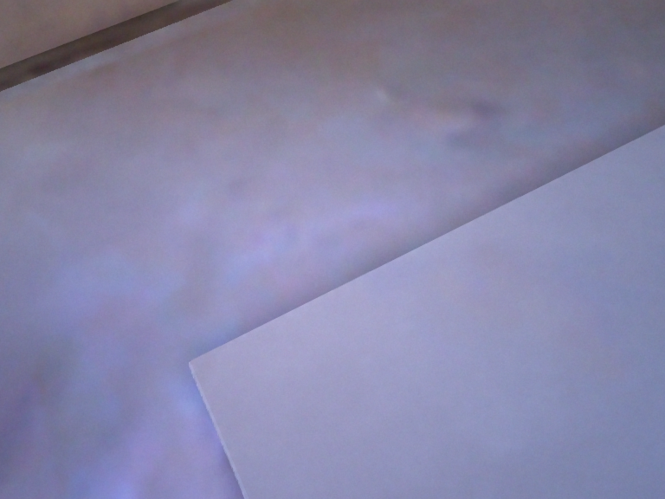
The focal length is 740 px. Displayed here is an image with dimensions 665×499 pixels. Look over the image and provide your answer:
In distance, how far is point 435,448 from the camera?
125 millimetres

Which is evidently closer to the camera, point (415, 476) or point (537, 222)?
point (415, 476)

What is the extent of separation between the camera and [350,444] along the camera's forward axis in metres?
0.127

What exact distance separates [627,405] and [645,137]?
0.183 feet

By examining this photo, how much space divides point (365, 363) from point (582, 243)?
0.047 m

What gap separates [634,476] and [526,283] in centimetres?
3.7

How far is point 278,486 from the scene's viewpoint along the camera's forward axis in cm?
12.4

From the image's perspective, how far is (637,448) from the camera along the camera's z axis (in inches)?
4.82

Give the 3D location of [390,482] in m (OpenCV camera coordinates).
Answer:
(0.010, 0.039, 0.123)

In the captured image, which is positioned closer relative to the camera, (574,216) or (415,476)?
(415,476)

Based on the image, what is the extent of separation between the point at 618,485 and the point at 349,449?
43 millimetres

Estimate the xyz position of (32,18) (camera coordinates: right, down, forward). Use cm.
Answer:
(-7.9, -6.1, 19.2)

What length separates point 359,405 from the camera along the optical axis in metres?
0.130

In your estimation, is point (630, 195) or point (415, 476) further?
point (630, 195)

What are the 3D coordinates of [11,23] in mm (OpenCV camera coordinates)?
(-84, -59, 190)

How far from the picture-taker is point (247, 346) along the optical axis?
0.449 ft

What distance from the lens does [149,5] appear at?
0.668 ft

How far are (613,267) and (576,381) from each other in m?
0.024

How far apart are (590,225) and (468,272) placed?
0.99 inches

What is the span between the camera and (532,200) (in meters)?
0.146

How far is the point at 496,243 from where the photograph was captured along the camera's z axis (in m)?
0.142
